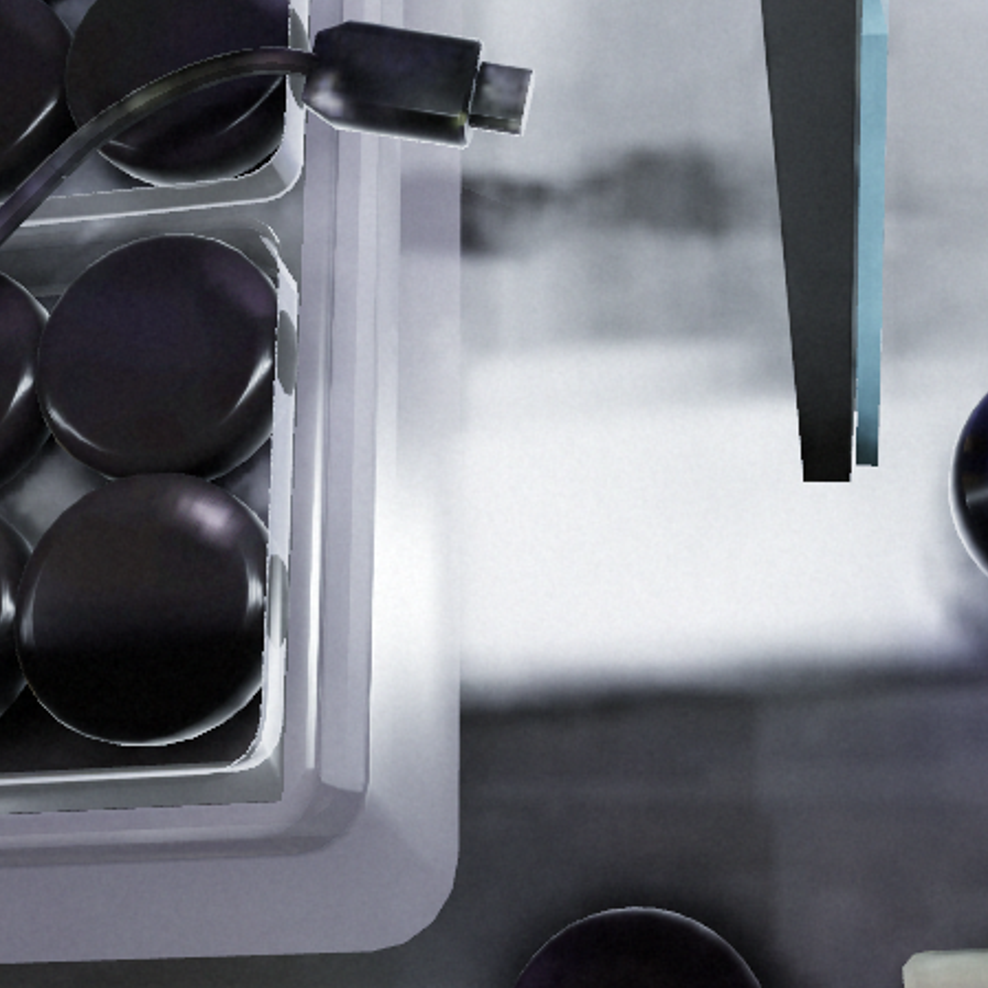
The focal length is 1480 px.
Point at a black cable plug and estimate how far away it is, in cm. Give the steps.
Pixel: (361, 62)
Opposite edges: (316, 69), (529, 103)
Size in the image = √((529 − 316)² + (103 − 69)²) = 216 px
Physical size ≈ 2.6 cm
Depth = focal length × physical size ÷ size in the image = 1480 × 2.6 ÷ 216 = 17.8 cm
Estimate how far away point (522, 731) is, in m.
0.18
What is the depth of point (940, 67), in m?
0.20
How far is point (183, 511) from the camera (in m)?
0.17
